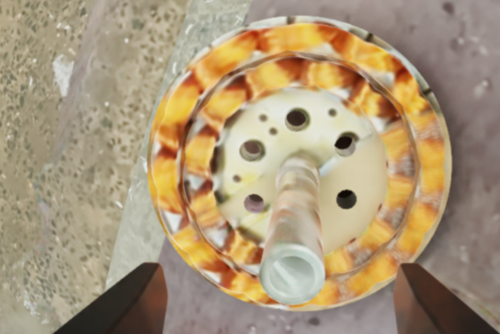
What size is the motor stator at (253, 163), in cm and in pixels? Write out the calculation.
Actual span ≈ 12.1 cm
Edges: (147, 163), (451, 163)
Span in pixels = 451 - 147 = 304 px
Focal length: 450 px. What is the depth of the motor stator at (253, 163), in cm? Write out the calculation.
Depth = focal length * actual span / span in pixels = 450 * 12.1 / 304 = 17.9 cm
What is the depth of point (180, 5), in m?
1.149
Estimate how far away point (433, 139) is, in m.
0.166
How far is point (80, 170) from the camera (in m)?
1.408
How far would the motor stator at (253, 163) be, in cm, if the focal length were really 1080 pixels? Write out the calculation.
Depth = focal length * actual span / span in pixels = 1080 * 12.1 / 304 = 43.0 cm
